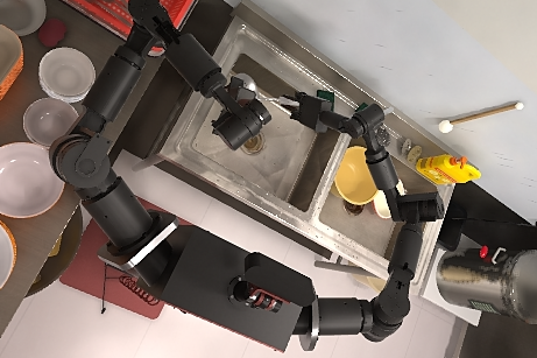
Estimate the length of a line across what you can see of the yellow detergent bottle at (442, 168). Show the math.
Actual span ≈ 23.5 cm
Edge pixels: (418, 170), (473, 167)
Span in the image = √((473 − 418)² + (170 − 167)²) = 55 px
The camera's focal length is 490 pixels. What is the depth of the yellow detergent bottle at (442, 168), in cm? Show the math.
Distance = focal length × actual span ÷ span in the image = 490 × 23.5 ÷ 55 = 209.4 cm
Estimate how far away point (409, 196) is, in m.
1.437
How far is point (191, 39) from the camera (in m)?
0.974
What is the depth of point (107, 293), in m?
2.142
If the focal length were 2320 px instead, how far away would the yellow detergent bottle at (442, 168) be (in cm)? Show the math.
Distance = focal length × actual span ÷ span in the image = 2320 × 23.5 ÷ 55 = 991.3 cm
